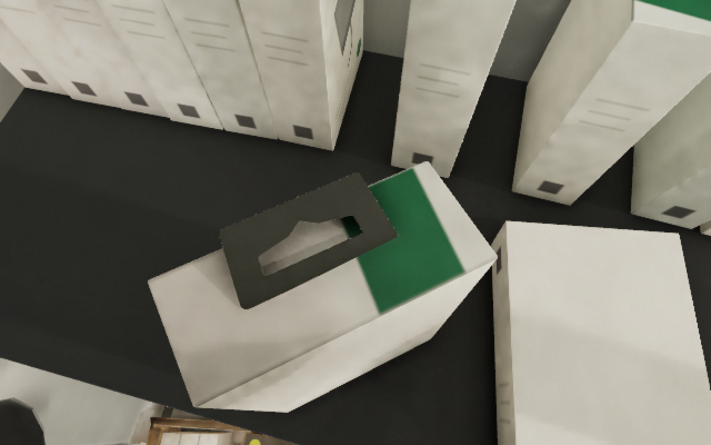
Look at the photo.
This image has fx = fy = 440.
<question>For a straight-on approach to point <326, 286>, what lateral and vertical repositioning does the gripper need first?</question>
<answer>Left by 1.5 centimetres, up by 0.5 centimetres</answer>
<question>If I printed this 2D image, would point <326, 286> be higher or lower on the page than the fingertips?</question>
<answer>Higher</answer>
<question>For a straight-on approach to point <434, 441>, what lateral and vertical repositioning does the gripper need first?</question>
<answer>Right by 4.1 centimetres, down by 14.9 centimetres</answer>
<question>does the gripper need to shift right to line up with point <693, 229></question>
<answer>Yes</answer>
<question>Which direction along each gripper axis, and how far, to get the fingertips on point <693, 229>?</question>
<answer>Right by 23.4 centimetres, down by 6.6 centimetres, forward by 20.1 centimetres</answer>
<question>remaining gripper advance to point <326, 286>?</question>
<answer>3.9 centimetres</answer>
